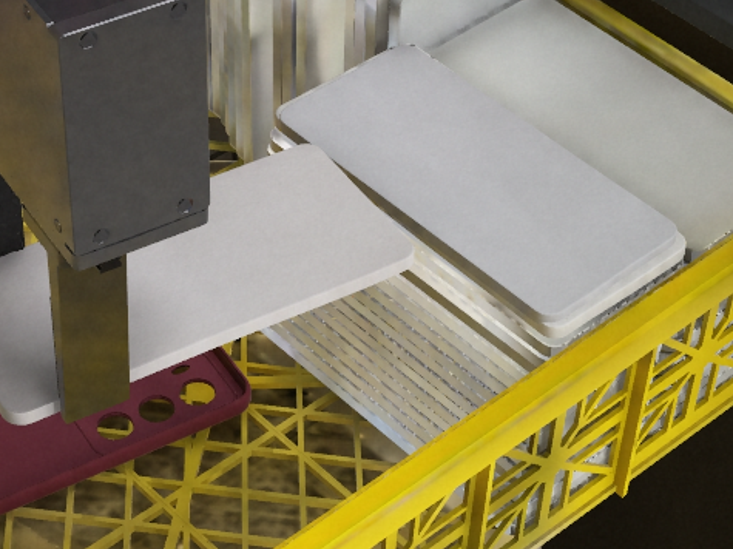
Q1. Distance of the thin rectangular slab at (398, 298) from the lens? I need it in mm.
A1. approx. 870 mm

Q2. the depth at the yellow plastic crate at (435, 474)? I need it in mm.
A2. approx. 765 mm

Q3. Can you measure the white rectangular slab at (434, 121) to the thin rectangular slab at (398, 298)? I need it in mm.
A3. approx. 71 mm

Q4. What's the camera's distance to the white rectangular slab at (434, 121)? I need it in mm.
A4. approx. 880 mm

